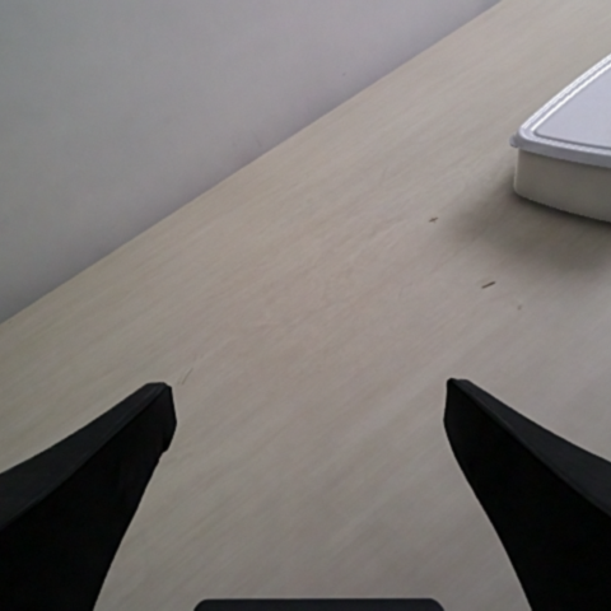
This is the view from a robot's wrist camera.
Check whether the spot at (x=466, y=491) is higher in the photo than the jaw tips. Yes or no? No
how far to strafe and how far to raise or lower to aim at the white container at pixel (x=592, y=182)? 23.5 cm right / 7.2 cm up
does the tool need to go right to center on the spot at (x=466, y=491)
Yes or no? Yes
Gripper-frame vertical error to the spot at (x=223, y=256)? 2.4 cm down
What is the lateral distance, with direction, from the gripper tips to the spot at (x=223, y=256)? 11.3 cm left
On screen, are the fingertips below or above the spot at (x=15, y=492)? Above
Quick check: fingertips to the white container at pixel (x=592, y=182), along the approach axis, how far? 19.1 cm
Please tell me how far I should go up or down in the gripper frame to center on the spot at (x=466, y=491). 10.6 cm down
